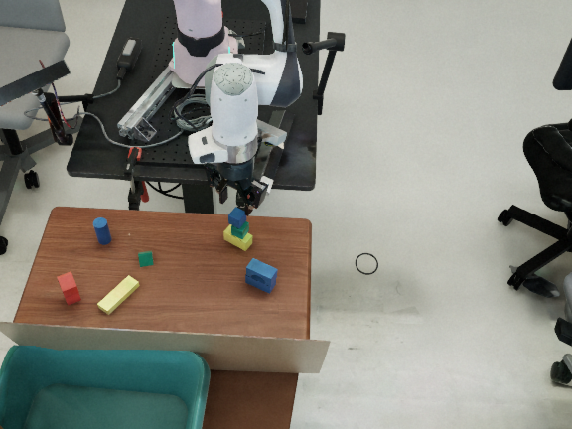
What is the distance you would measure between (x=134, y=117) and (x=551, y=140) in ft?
4.138

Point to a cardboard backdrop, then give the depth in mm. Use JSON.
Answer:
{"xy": [284, 357], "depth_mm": 1318}

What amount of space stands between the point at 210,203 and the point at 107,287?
1.472 ft

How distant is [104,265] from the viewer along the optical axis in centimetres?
146.2

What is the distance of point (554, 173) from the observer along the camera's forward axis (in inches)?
78.77

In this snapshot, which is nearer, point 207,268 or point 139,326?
point 139,326

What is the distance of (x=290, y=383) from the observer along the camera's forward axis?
145.0 centimetres

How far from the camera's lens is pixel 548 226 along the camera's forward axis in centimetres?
240.6

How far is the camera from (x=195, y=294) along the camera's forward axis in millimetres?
1423

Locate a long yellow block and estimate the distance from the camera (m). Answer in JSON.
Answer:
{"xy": [118, 292], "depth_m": 1.402}

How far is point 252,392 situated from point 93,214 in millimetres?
545

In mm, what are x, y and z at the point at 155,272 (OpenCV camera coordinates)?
(-283, 126, 1455)

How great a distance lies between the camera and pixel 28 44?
2362mm

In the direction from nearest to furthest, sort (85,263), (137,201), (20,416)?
(20,416) → (85,263) → (137,201)

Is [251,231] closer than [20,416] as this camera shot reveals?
No

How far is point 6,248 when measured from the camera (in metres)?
2.362

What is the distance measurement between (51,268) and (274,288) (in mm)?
482

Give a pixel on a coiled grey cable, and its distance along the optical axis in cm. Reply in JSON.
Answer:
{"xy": [185, 126], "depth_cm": 168.2}

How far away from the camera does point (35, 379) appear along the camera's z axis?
4.609 feet

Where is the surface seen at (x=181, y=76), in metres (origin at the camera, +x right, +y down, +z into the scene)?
(-0.272, -0.357, 1.741)
